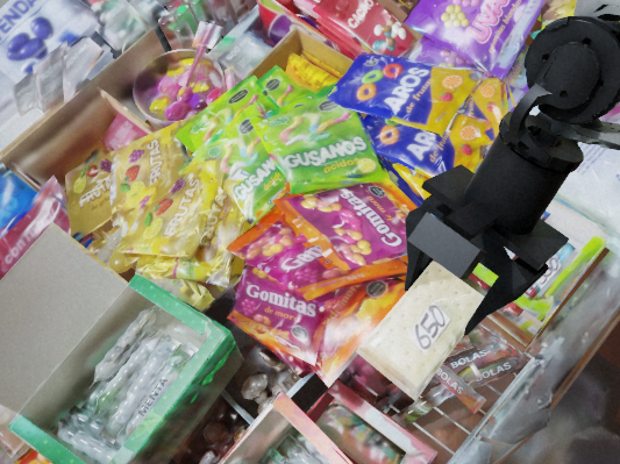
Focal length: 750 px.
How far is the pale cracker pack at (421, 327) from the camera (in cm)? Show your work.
True span ~ 5.7 cm
Opposite edges: (394, 307), (452, 350)
Span in the image = sqrt((452 - 394)**2 + (350 - 307)**2) = 72 px
Depth = focal length * true span / span in the image = 750 * 5.7 / 72 = 59.4 cm
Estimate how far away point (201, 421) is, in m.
0.739
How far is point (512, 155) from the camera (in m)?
0.505
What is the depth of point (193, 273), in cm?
75.0
